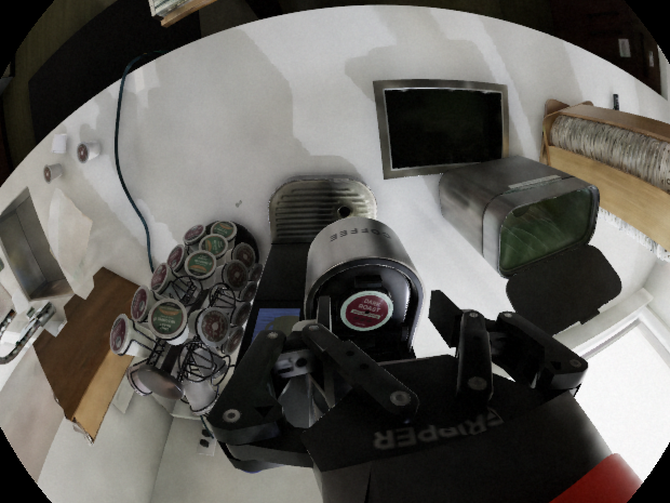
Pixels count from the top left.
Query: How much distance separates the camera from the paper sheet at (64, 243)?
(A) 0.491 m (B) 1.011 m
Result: (A) 0.491 m
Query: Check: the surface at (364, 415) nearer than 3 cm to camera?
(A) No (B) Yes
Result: (A) No
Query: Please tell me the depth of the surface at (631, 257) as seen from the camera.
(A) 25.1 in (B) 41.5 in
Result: (A) 25.1 in
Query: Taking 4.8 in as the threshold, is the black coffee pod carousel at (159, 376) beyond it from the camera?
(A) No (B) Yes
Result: (B) Yes
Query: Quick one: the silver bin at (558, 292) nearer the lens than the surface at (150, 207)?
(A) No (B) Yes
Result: (B) Yes
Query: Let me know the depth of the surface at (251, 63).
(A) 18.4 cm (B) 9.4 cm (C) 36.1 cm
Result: (C) 36.1 cm
